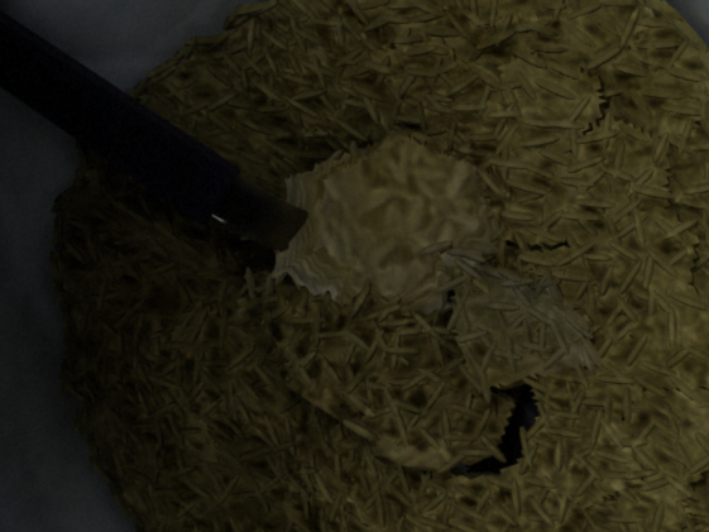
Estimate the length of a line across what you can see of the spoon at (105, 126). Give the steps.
Real size ≈ 1.2 cm
Edge pixels: (91, 150), (127, 94)
Size in the image = √((127 − 91)² + (150 − 94)²) = 67 px
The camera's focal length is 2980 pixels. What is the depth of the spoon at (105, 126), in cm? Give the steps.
Distance = focal length × real size ÷ size in the image = 2980 × 1.2 ÷ 67 = 53.4 cm
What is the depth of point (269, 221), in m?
0.562
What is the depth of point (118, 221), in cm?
57.8
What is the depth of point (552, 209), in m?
0.539
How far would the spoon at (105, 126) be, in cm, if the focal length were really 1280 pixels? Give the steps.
Distance = focal length × real size ÷ size in the image = 1280 × 1.2 ÷ 67 = 22.9 cm
